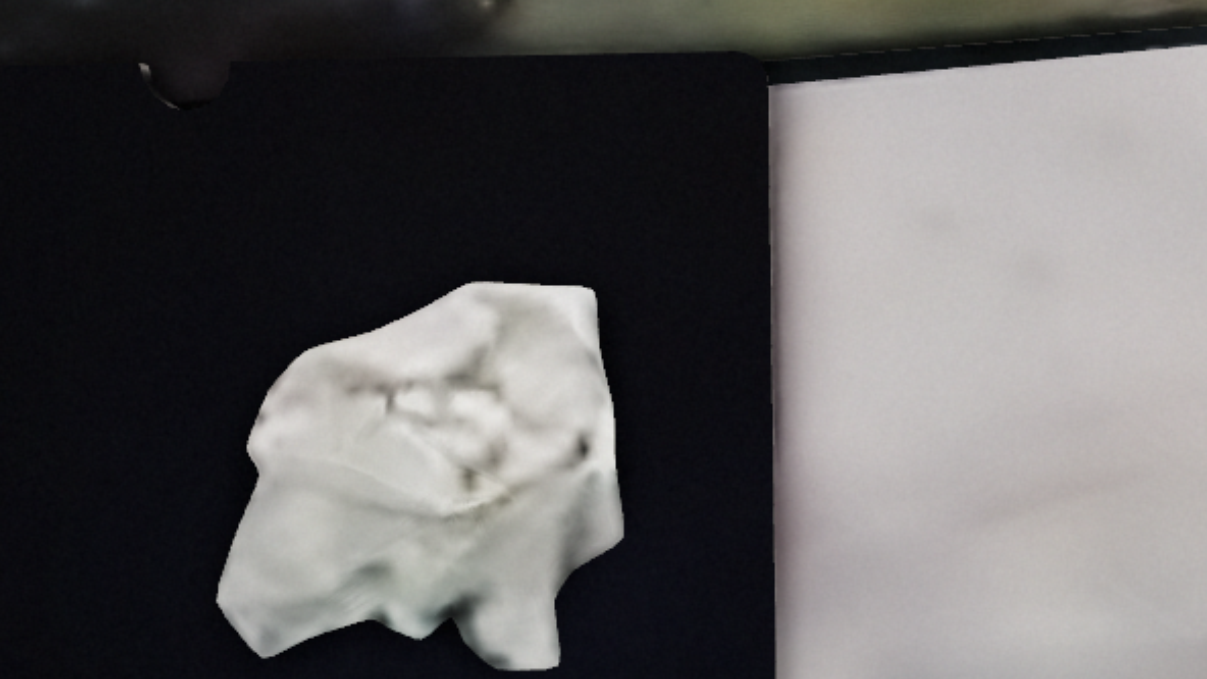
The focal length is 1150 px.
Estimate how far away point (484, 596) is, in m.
0.384
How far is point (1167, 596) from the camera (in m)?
0.383
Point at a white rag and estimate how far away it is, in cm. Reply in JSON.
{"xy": [484, 523], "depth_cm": 37.9}
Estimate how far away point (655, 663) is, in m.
0.389
